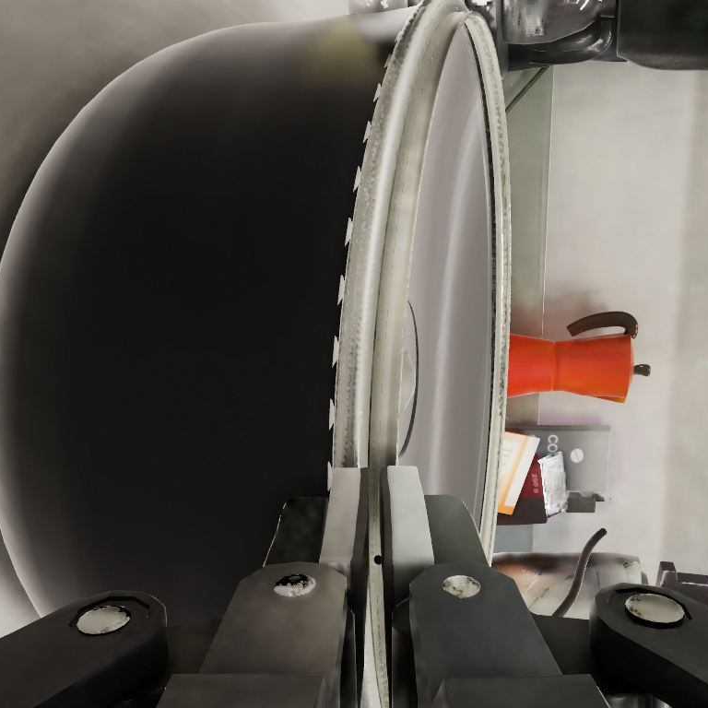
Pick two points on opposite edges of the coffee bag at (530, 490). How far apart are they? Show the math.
Physical span ≈ 9.2 cm
Opposite edges: (529, 467), (533, 524)
Span in the image = sqrt((533 - 529)^2 + (524 - 467)^2) = 57 px
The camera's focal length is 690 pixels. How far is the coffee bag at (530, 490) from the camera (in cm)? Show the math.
Depth = focal length * physical span / span in the image = 690 * 9.2 / 57 = 111.4 cm
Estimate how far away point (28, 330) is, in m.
0.153
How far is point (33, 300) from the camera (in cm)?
15.4
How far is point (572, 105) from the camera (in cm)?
104.1
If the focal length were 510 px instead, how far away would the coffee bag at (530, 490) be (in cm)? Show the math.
Depth = focal length * physical span / span in the image = 510 * 9.2 / 57 = 82.3 cm
